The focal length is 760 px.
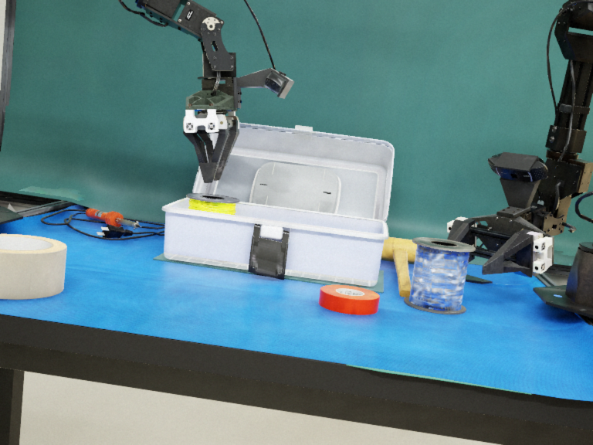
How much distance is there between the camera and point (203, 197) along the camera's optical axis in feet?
3.71

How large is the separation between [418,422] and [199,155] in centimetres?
48.7

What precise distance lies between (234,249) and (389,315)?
0.829 feet

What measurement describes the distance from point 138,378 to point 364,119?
0.73 metres

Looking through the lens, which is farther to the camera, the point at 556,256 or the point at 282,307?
the point at 556,256

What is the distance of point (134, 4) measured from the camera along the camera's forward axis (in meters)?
1.42

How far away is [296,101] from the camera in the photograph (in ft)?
4.61

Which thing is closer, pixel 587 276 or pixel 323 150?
pixel 587 276

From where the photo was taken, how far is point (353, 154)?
53.20 inches

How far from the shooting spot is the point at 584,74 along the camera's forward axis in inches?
43.05

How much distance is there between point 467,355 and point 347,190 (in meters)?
0.59

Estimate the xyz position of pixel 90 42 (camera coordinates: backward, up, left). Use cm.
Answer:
(-143.2, 33.9, 38.7)

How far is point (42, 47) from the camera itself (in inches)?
56.81

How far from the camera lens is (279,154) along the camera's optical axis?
54.19 inches

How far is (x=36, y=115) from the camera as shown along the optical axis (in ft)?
4.79

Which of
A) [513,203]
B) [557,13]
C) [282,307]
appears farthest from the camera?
[557,13]

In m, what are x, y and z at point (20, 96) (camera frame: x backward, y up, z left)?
(-1.458, 0.242, 0.528)
